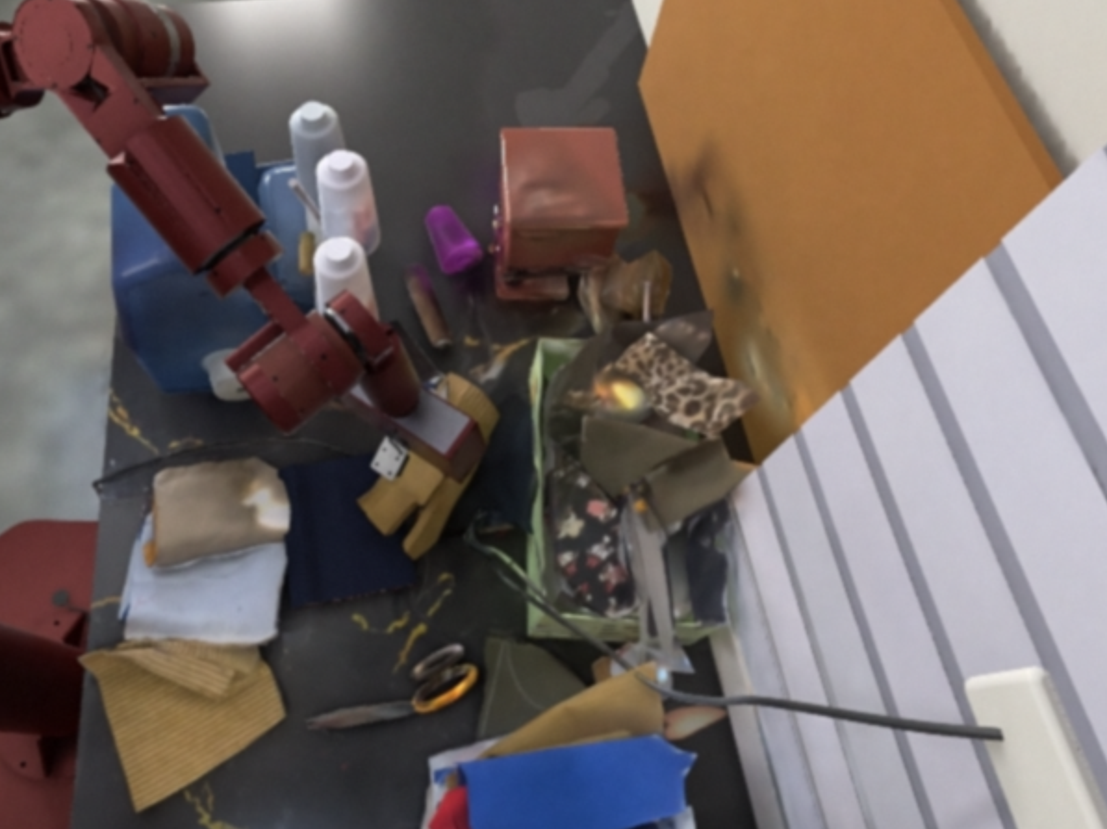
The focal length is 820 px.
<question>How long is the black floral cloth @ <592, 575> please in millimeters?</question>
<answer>152</answer>
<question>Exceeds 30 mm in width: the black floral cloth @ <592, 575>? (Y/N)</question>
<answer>Y</answer>
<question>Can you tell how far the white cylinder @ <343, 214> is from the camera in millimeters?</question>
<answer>795</answer>
